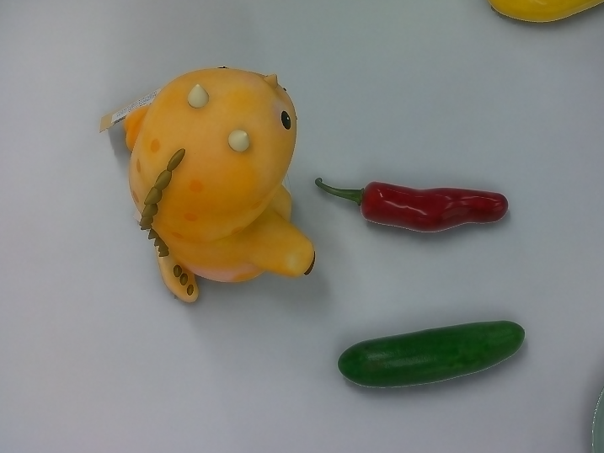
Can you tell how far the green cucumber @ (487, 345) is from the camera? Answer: Relative to the camera, the green cucumber @ (487, 345) sits at a depth of 96.1 cm.
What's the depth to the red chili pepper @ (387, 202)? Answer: Measured from the camera, the red chili pepper @ (387, 202) is 98.3 cm away.
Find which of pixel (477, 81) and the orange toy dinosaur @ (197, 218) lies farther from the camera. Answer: Of pixel (477, 81) and the orange toy dinosaur @ (197, 218), the more remote from the camera is pixel (477, 81).
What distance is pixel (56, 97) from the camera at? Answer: By my estimate, pixel (56, 97) is 102.9 cm from the camera.
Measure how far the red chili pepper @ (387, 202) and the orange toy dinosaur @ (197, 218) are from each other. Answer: From the red chili pepper @ (387, 202) to the orange toy dinosaur @ (197, 218) it is 21.4 cm.
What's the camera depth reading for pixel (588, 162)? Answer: Pixel (588, 162) is at a depth of 106.1 cm.
